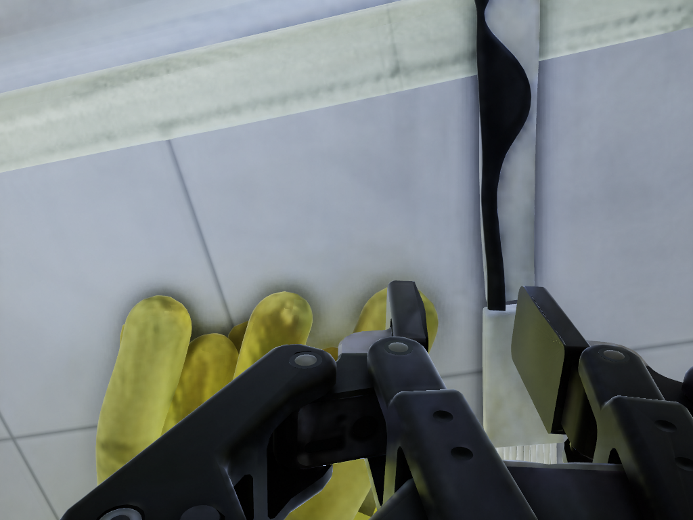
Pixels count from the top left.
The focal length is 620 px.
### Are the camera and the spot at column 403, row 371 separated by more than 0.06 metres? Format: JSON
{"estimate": true}

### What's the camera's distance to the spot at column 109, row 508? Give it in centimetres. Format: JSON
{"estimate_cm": 8}

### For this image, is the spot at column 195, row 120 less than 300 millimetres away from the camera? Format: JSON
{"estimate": true}

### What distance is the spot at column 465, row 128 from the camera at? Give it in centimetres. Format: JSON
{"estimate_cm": 20}

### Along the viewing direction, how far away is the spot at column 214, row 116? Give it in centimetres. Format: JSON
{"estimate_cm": 20}

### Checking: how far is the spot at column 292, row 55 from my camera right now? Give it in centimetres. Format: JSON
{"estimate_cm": 19}

